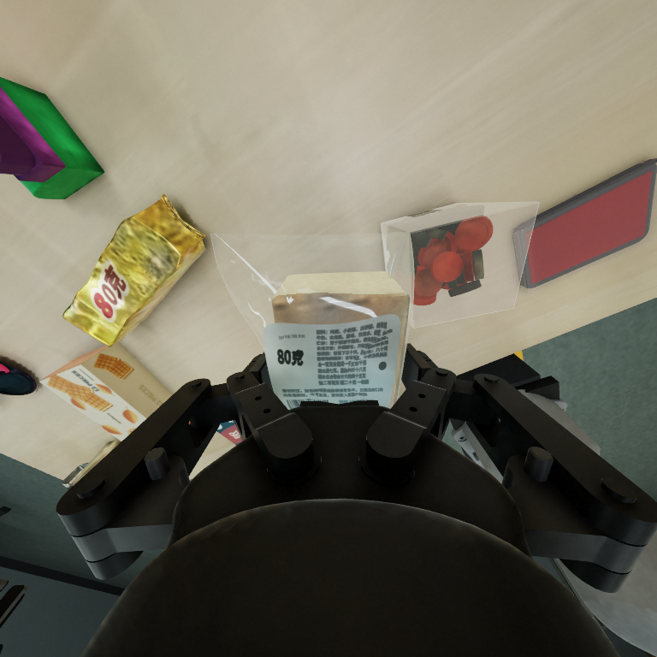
Input: Roughly how far is the gold snack packet located at x=121, y=295 from pixel x=195, y=248 in the actual scene (mm)?
Output: 96
Input: Who's farther from the camera here, pixel x=523, y=414 or pixel x=127, y=57?
Output: pixel x=127, y=57
Input: how about pixel x=57, y=161, is it farther than 400 mm from the camera
Return a boolean.
Output: false
